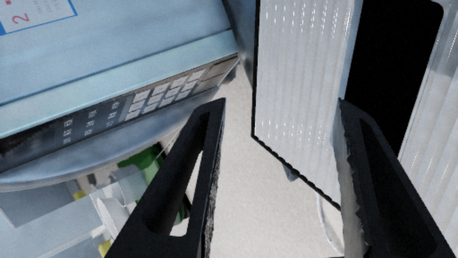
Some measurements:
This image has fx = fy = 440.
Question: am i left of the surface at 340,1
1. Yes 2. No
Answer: 1.

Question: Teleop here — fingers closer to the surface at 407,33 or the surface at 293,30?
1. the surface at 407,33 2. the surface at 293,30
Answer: 2.

